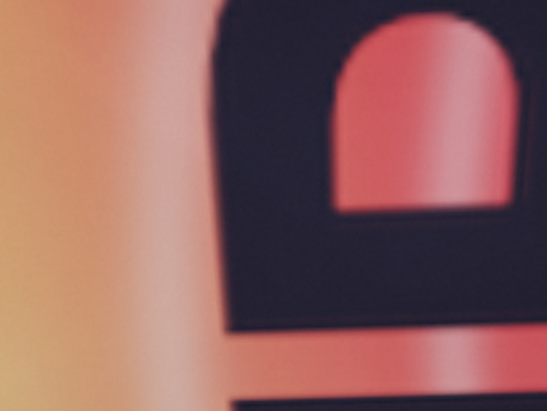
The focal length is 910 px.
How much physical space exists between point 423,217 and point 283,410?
12 mm

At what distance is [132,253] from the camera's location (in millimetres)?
40

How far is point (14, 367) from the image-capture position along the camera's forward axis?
0.042 m

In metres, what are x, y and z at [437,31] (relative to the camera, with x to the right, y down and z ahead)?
(0.006, -0.007, 0.036)

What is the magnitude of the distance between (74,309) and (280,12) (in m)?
0.016

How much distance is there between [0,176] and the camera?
0.126 ft

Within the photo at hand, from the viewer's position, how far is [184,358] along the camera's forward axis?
0.042m

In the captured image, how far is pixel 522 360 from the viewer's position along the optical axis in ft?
0.137

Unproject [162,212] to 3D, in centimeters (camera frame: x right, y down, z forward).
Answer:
(-0.5, 0.0, 3.9)

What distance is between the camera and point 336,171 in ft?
0.125

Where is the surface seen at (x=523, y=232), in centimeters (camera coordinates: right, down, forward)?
(1.1, 0.1, 3.9)

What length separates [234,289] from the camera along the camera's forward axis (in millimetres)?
40

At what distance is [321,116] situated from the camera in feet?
0.122

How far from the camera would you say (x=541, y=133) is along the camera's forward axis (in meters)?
0.037

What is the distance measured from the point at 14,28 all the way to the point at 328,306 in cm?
1.8
